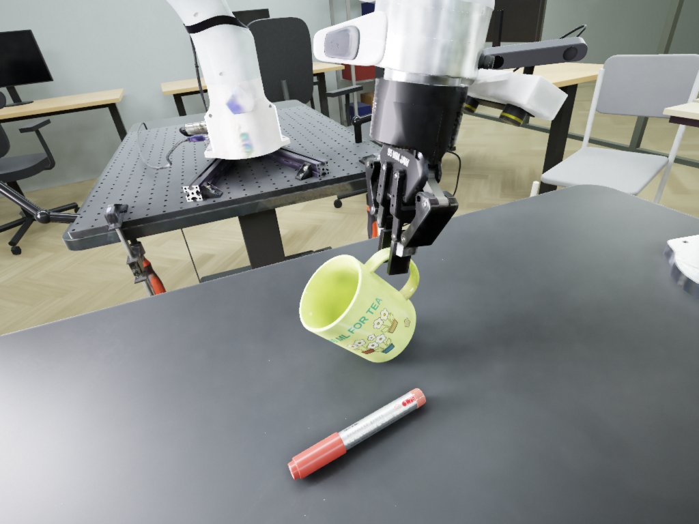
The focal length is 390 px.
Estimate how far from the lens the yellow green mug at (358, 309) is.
approximately 36.2cm
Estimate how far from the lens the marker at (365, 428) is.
approximately 35.0cm
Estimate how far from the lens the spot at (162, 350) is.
approximately 48.6cm
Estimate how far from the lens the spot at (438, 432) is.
approximately 35.8cm
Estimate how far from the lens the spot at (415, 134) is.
approximately 30.5cm
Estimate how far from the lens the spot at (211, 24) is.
approximately 68.1cm
